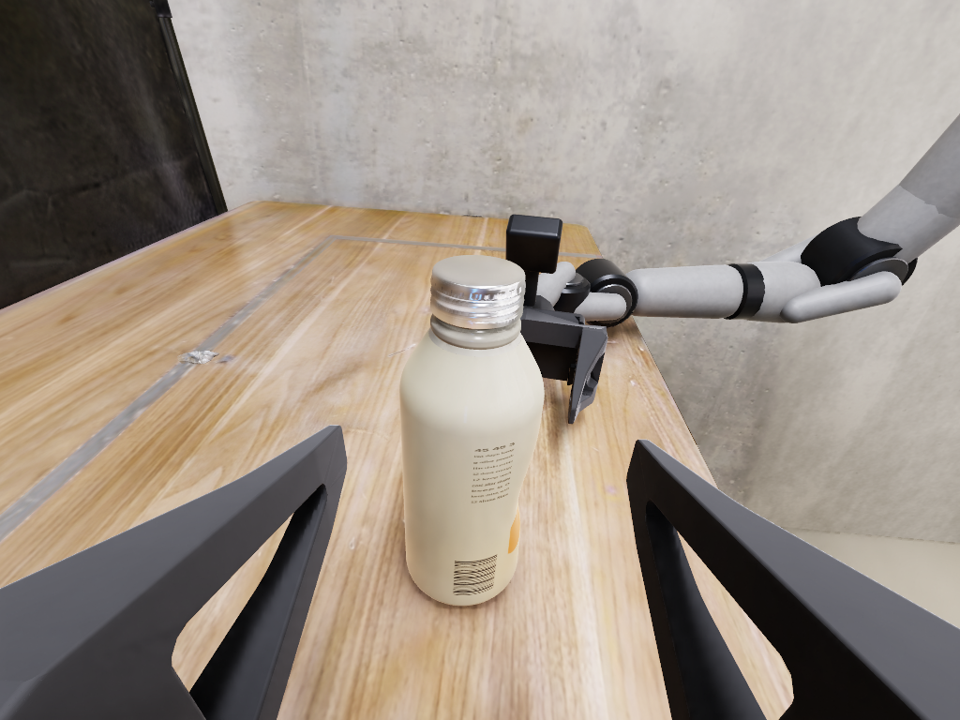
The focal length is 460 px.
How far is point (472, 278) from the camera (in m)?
0.173
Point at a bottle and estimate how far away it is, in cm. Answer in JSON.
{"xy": [474, 373], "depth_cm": 18.0}
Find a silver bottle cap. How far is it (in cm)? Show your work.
Location: (484, 301)
Opposite edges: (430, 292), (524, 292)
Span in the image = 524 - 430 = 94 px
Real span ≈ 3.7 cm
Depth = focal length × real span / span in the image = 460 × 3.7 / 94 = 18.1 cm
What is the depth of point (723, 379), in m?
1.163
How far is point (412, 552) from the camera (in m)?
0.244
